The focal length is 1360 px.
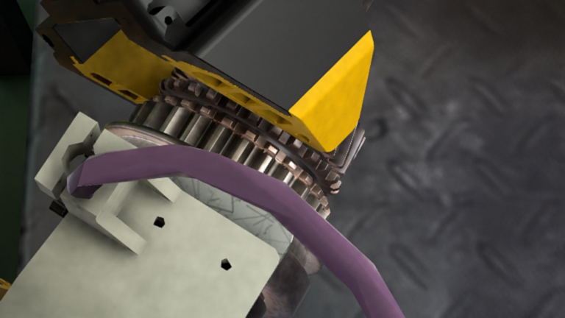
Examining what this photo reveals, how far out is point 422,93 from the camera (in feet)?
2.026

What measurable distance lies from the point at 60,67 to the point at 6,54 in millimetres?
730

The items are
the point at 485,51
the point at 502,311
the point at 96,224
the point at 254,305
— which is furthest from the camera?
the point at 485,51

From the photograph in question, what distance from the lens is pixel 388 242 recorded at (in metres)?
0.594

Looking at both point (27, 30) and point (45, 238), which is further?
point (27, 30)

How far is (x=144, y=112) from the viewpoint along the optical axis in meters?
0.428

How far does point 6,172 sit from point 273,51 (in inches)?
39.63

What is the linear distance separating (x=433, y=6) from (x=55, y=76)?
0.584ft

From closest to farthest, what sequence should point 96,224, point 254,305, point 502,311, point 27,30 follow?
point 96,224 → point 254,305 → point 502,311 → point 27,30

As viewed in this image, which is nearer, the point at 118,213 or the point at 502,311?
the point at 118,213

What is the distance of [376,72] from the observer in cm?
62.2

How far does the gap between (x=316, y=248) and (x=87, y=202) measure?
7.8cm

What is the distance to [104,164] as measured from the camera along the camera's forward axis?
1.000 ft

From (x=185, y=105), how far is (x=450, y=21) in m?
0.241

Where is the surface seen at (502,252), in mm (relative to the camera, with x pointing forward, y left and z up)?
(591, -95, -40)

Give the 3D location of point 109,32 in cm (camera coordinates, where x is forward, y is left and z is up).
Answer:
(46.2, 5.9, 4.3)

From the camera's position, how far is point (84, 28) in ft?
1.504

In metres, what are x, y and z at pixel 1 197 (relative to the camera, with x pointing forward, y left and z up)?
(1.342, 0.277, -0.038)

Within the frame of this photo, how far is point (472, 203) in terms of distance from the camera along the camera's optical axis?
0.599m

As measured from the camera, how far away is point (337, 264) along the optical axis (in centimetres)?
25.7

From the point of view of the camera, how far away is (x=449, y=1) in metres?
0.633

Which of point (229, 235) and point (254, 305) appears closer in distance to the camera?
point (229, 235)

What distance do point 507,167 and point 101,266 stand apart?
302mm
